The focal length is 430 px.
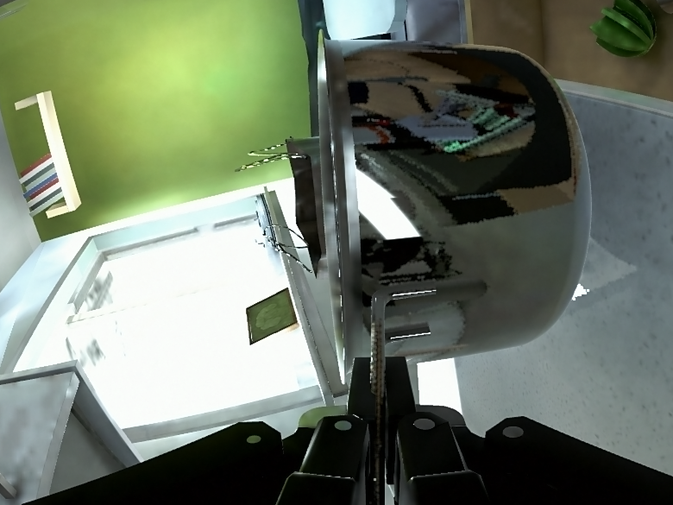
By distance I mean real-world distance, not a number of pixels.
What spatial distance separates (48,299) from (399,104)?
5.995 ft

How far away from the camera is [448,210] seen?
0.445ft

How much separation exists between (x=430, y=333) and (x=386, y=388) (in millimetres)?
49

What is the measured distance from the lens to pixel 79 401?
1.750ft

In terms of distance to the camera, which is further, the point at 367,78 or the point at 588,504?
the point at 367,78

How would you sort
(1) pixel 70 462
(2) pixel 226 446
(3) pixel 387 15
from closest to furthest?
(2) pixel 226 446, (1) pixel 70 462, (3) pixel 387 15

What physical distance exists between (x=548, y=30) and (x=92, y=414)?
0.803m

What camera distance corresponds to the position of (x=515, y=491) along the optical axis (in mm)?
75

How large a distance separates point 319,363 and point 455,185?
0.869 m

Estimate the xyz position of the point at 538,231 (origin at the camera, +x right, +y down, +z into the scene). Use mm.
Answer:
(71, -7, 140)

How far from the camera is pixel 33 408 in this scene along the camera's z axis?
0.440 m

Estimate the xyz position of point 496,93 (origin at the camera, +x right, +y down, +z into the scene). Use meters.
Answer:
(0.058, -0.058, 0.143)

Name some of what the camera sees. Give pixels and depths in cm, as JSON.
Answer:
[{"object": "silver pot", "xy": [409, 142], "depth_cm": 13.5}, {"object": "dark brown bag", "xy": [307, 215], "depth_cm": 102.1}]

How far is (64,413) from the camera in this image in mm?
444

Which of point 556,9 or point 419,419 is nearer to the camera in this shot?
point 419,419

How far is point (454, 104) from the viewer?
0.139 meters

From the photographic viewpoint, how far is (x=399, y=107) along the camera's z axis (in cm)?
13.8

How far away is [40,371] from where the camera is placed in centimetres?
50.1
